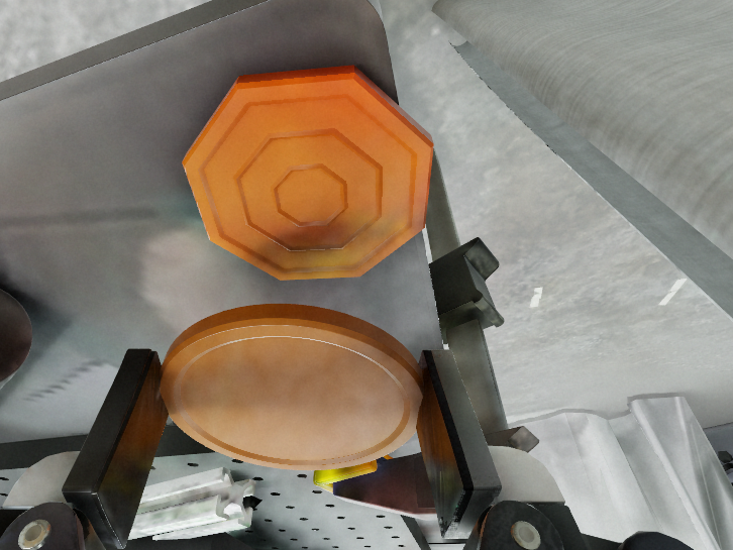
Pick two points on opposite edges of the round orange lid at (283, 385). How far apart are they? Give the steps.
Real span: about 6.3 cm
Opposite edges: (160, 367), (420, 405)
Span in the image = sqrt((420 - 160)^2 + (405 - 367)^2) = 263 px
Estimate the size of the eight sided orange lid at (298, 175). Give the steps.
Real span: about 6.2 cm
Opposite edges: (190, 186), (432, 163)
Span in the image = sqrt((432 - 190)^2 + (186 - 163)^2) = 243 px
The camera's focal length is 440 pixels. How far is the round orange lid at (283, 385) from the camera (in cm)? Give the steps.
Distance from the camera = focal length * real span / span in the image = 440 * 6.3 / 263 = 10.5 cm
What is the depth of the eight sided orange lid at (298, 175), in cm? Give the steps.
Distance from the camera = focal length * real span / span in the image = 440 * 6.2 / 243 = 11.2 cm
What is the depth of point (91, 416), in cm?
23.1
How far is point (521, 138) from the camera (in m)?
1.007
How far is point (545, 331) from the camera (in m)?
1.526
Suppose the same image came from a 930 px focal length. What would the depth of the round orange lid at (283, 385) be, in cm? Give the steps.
Distance from the camera = focal length * real span / span in the image = 930 * 6.3 / 263 = 22.3 cm
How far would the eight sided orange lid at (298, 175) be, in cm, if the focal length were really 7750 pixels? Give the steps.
Distance from the camera = focal length * real span / span in the image = 7750 * 6.2 / 243 = 197.7 cm
